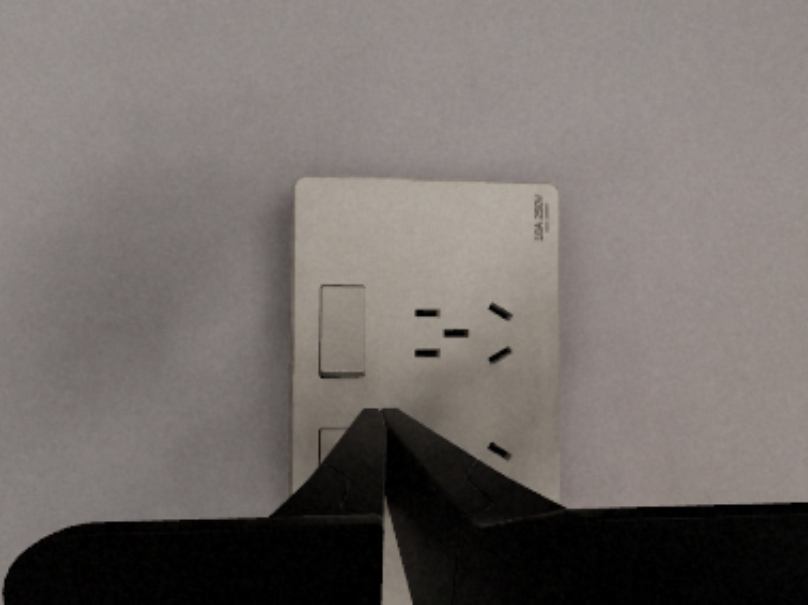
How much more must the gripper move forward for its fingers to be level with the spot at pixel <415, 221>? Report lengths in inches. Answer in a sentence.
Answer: Measured along the approach axis, the fingertips are short of the spot at pixel <415, 221> by 1.8 inches.
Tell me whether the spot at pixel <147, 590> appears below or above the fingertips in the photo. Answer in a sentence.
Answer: The spot at pixel <147, 590> appears below the fingertips in the photo.
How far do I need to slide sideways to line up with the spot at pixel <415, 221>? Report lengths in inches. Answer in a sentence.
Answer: For the fingers to line up with the spot at pixel <415, 221>, the hand should shift 0.6 inches right.
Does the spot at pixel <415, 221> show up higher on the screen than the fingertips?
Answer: Yes.
